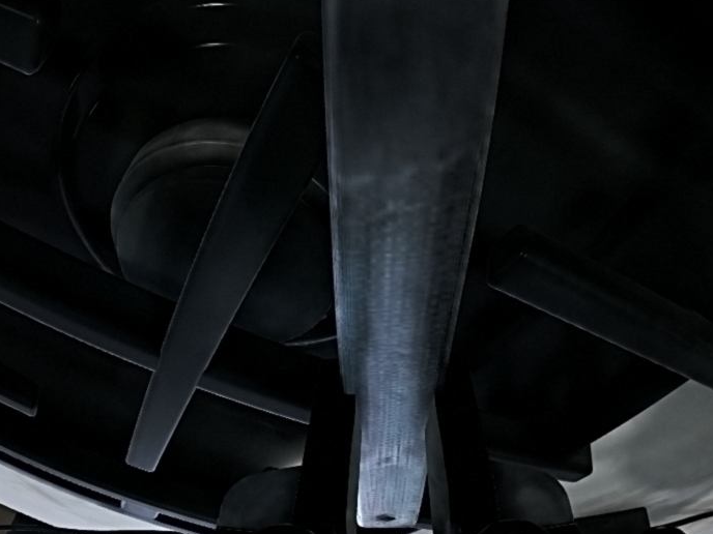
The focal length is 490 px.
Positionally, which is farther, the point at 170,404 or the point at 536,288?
the point at 170,404

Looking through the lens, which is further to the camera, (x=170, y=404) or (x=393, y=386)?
(x=170, y=404)

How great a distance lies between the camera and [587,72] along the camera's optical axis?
0.341ft

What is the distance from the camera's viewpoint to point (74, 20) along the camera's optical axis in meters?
0.098

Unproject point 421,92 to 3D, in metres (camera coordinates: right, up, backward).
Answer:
(0.005, 0.012, -0.034)

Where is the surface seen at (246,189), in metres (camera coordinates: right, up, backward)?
(-0.016, 0.011, -0.067)

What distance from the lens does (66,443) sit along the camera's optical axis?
0.174 metres

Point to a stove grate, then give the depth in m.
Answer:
[230,258], 0.077 m

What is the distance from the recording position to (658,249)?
0.128 metres

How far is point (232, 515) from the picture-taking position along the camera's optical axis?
2.54 inches

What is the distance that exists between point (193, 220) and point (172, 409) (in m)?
0.047

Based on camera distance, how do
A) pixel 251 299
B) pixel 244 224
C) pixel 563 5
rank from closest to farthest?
pixel 244 224
pixel 563 5
pixel 251 299

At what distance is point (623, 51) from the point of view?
99 mm

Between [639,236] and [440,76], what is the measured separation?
12.7 centimetres

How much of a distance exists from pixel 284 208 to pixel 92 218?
0.303 feet

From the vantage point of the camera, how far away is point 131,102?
10.6cm

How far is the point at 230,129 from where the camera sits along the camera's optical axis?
105mm

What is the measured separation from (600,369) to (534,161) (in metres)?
0.075
